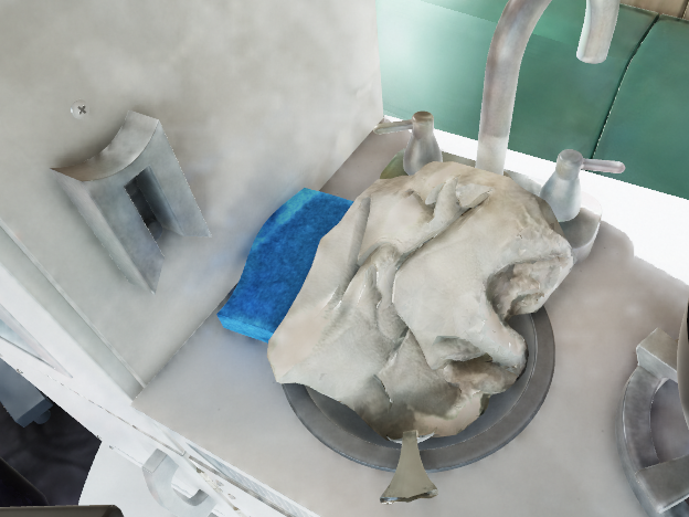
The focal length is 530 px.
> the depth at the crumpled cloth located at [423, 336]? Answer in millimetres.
Approximately 306 mm.
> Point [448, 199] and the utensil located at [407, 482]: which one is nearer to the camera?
The utensil located at [407, 482] is the nearer one.
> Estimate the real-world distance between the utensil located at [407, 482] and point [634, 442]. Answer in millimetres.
That's roughly 126 mm.
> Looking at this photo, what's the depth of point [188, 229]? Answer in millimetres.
278 mm.
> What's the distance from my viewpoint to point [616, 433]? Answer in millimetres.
Its depth is about 262 mm.
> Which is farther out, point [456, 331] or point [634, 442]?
Point [456, 331], it's more distant.
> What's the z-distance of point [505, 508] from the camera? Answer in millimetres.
I'd say 248 mm.
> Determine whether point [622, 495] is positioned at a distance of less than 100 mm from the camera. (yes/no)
no
